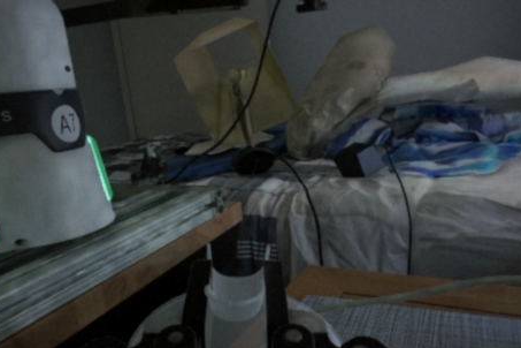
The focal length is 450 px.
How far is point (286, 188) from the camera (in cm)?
106.0
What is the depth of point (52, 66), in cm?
42.1
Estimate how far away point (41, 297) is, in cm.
40.3
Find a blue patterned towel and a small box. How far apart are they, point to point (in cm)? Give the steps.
Blue patterned towel: at (408, 163), depth: about 114.4 cm
Small box: at (359, 161), depth: about 109.6 cm
Difference in the image plane: about 13.7 cm
Depth difference = 114.4 - 109.6 = 4.8 cm
Straight-line distance = sqrt(difference in the image plane^2 + depth difference^2) = sqrt(13.7^2 + 4.8^2) = 14.5 cm
